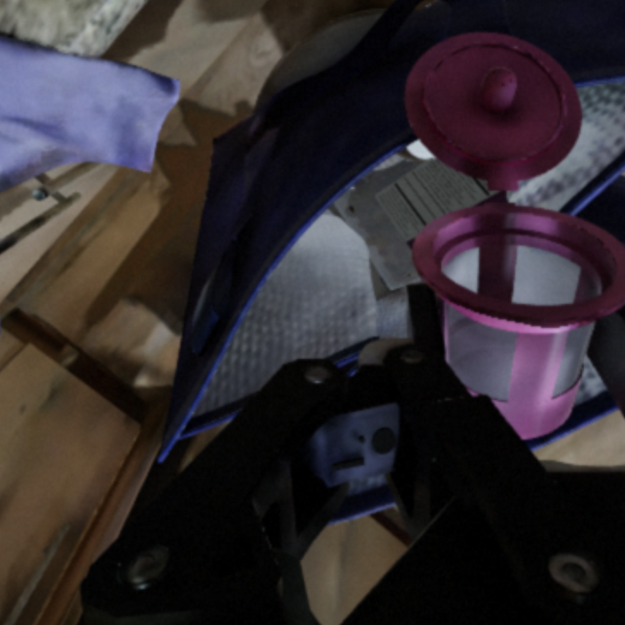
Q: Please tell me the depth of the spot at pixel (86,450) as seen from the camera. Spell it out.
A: One thousand three hundred thirty-two millimetres
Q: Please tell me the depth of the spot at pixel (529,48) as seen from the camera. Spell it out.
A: One hundred seventy-four millimetres
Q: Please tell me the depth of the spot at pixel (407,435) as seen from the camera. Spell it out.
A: One hundred twenty-one millimetres
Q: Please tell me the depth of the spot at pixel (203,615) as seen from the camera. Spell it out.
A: Seventy-seven millimetres
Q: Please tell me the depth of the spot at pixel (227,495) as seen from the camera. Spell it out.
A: Ninety-two millimetres
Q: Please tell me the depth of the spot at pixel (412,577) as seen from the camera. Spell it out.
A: Eighty millimetres
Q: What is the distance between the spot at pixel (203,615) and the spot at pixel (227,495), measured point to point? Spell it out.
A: Seventeen millimetres
